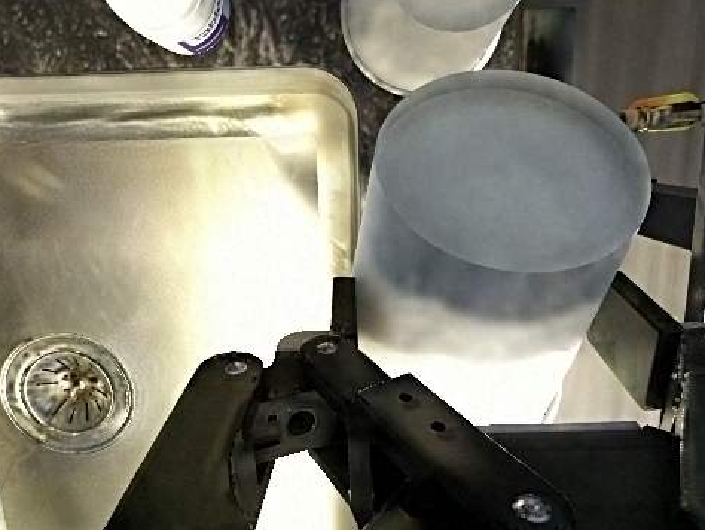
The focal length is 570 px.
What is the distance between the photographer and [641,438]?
0.093 m

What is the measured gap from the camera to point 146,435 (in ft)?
1.742

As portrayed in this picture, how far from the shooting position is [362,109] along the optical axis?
327mm

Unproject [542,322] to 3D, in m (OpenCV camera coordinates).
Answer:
(0.041, 0.013, 0.122)

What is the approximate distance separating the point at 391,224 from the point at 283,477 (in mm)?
476

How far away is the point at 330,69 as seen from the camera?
0.323 metres

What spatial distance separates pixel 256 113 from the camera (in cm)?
46.3

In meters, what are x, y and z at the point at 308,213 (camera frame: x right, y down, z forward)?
(-0.037, -0.043, 0.485)

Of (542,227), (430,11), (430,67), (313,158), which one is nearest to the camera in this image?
(542,227)

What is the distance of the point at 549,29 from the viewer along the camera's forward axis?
101.0 cm

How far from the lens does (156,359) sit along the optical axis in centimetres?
51.5

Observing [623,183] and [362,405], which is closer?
[362,405]

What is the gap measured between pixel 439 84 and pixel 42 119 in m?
0.429

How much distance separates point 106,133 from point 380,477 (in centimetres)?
45.0

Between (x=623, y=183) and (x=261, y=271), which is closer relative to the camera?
(x=623, y=183)

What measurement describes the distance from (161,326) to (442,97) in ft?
1.394

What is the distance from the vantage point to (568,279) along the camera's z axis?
111 millimetres
